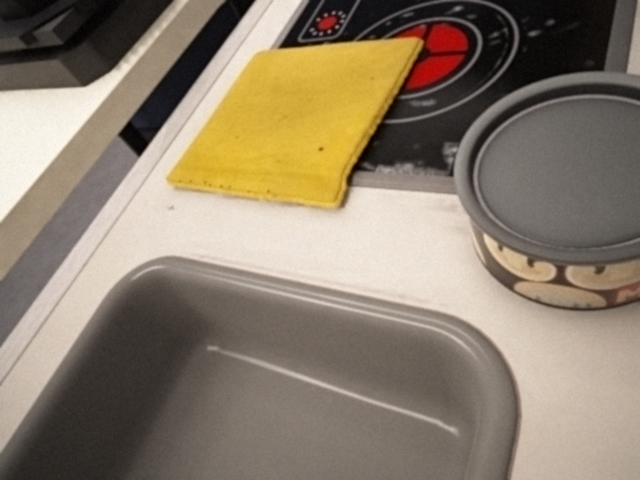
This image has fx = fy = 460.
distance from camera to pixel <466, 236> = 16.8 centimetres
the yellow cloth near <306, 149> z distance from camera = 21.8 centimetres
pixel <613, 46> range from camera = 19.1 centimetres
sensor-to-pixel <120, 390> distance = 22.1 centimetres
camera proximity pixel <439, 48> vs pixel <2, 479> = pixel <2, 479>
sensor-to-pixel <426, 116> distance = 21.0 centimetres
